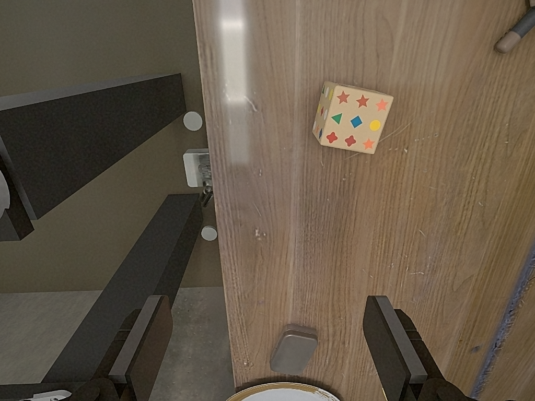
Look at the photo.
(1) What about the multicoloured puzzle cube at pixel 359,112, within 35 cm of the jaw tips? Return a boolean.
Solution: True
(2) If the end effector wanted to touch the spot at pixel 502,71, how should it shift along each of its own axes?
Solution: Right 25.5 cm / up 9.1 cm / forward 24.6 cm
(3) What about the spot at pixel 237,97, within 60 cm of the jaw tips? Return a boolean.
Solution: True
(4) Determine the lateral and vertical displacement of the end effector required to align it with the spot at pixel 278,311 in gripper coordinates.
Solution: Right 1.8 cm / down 26.3 cm
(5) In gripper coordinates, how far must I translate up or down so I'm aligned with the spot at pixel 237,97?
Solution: Up 6.4 cm
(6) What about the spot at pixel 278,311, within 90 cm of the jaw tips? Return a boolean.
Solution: True
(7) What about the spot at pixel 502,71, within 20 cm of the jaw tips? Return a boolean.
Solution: False
